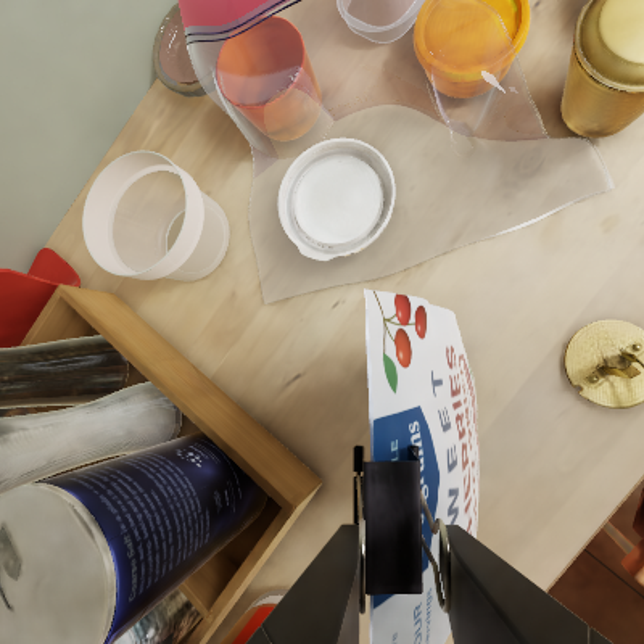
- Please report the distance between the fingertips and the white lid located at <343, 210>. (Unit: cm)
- Around 24.8 cm
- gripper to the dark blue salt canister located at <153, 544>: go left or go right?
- Left
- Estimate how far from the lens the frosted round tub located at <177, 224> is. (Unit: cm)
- Around 33.9 cm
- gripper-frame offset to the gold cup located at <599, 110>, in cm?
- Right by 14.1 cm, up by 17.3 cm and forward by 15.6 cm
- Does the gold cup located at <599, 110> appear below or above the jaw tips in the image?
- Above
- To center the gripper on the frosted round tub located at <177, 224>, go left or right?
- Left
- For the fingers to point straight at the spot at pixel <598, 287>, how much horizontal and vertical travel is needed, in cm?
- Right by 15.7 cm and up by 6.4 cm
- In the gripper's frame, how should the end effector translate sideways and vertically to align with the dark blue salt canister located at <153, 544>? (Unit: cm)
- Left by 10.8 cm and down by 6.2 cm
